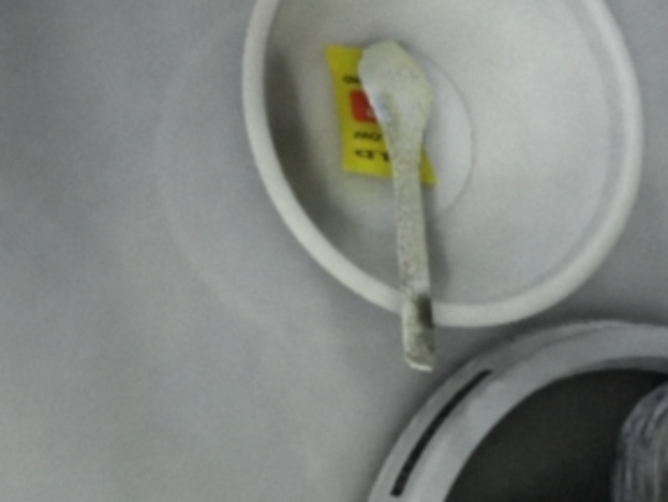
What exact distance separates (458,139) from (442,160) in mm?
11

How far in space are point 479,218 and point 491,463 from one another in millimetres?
93

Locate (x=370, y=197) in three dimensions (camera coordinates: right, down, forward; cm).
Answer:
(1.3, -2.0, 45.3)

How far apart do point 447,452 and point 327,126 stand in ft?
0.414

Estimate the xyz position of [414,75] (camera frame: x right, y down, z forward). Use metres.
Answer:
(0.030, -0.066, 0.456)

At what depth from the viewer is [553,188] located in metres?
0.462

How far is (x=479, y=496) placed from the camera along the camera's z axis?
43.5cm

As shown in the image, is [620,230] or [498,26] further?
[498,26]

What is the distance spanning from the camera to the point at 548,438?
1.480 feet

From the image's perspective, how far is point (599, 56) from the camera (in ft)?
1.482

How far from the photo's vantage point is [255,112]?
383 mm

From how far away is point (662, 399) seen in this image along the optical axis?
18.05 inches

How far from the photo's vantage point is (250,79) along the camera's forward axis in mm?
385

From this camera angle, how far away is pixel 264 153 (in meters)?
0.383

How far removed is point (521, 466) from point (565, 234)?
8.5 cm
